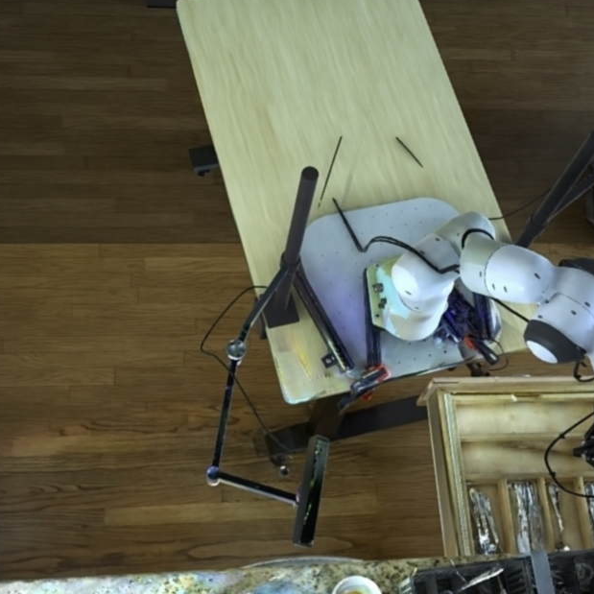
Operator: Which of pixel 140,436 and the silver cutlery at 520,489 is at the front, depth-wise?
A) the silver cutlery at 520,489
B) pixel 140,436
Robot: A)
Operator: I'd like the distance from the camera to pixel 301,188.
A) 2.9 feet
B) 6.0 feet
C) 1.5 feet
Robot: B)
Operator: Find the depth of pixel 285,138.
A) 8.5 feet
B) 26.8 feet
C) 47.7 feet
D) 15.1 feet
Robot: A)
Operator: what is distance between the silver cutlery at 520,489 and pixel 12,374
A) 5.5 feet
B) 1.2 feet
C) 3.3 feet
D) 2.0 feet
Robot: A)
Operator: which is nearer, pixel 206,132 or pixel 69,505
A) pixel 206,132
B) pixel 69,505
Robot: B)
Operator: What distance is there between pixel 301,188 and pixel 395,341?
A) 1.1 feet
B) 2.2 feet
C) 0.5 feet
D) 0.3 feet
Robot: B)
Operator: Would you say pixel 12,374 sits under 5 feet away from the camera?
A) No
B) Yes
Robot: A)
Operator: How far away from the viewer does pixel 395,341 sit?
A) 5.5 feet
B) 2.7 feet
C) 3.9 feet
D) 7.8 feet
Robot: D)
